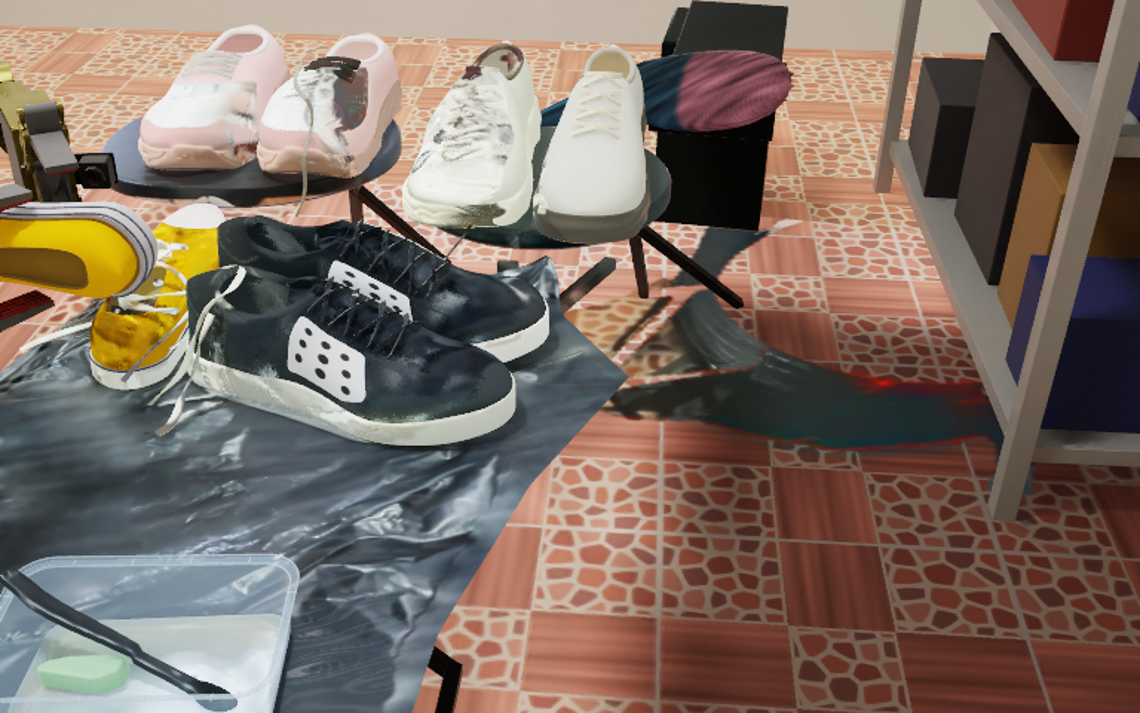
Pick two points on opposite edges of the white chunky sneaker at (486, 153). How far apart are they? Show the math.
Actual size ≈ 12.4 cm
Edges: (426, 129), (532, 173)
Apparent size = √((532 − 426)² + (173 − 129)²) = 115 px
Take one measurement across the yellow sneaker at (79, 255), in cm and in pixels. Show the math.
Actual size ≈ 6.9 cm
Edges: (79, 202), (79, 295)
Apparent size = 295 − 202 = 93 px
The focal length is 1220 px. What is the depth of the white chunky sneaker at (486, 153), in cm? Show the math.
Distance = focal length × actual size ÷ apparent size = 1220 × 12.4 ÷ 115 = 131.5 cm
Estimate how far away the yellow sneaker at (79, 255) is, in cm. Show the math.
Distance = focal length × actual size ÷ apparent size = 1220 × 6.9 ÷ 93 = 90.5 cm
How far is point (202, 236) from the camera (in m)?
1.283
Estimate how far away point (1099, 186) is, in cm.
133.7
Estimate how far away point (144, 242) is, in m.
0.889
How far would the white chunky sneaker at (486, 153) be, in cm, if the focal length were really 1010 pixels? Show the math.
Distance = focal length × actual size ÷ apparent size = 1010 × 12.4 ÷ 115 = 108.9 cm
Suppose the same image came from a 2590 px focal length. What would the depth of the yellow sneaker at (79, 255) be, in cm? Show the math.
Distance = focal length × actual size ÷ apparent size = 2590 × 6.9 ÷ 93 = 192.2 cm
